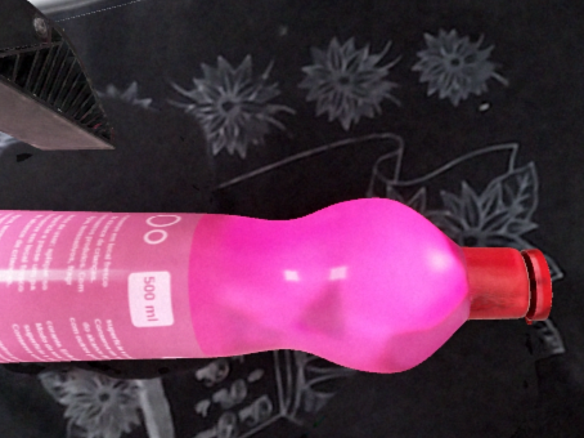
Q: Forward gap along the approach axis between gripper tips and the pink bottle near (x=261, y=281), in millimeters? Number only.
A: 16
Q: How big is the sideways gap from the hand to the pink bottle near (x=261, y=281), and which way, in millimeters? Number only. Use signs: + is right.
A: 56
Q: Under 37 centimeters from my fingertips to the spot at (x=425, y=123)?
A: yes
